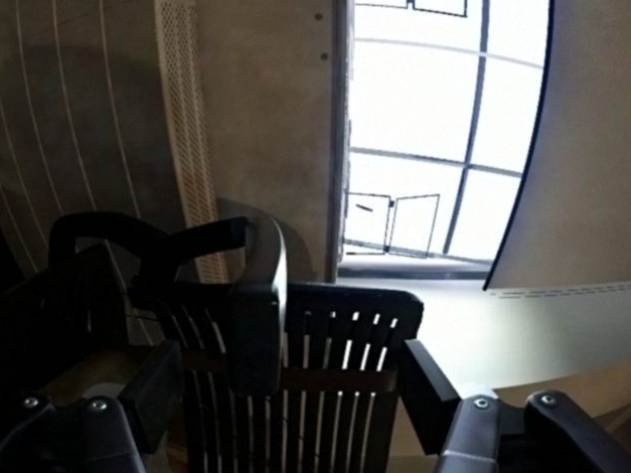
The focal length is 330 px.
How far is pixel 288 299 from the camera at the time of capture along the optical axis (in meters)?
0.302

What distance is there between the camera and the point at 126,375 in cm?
31.6

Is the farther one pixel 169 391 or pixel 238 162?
pixel 238 162

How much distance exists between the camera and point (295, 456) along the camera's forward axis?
42.1 cm

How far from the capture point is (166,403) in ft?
0.285

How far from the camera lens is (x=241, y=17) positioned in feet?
1.088

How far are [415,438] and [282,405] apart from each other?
2.804 feet

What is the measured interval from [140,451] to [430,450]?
8.0 cm

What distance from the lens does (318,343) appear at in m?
0.368

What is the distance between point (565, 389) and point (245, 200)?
119.2 cm

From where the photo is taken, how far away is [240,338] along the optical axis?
107mm

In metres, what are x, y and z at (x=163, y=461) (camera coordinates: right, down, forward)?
(-0.227, 0.356, 0.386)

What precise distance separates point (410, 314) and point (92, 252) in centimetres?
38.5

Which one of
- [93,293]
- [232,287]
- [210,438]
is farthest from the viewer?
[210,438]

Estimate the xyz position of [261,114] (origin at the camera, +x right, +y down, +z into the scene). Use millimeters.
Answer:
(-71, -161, 405)

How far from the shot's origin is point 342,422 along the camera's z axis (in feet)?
1.424

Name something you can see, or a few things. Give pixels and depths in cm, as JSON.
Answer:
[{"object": "black chair", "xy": [251, 372], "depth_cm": 11.0}, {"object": "curved dark brown band", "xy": [288, 377], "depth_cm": 36.6}]

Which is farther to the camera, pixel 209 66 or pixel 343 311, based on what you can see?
pixel 209 66
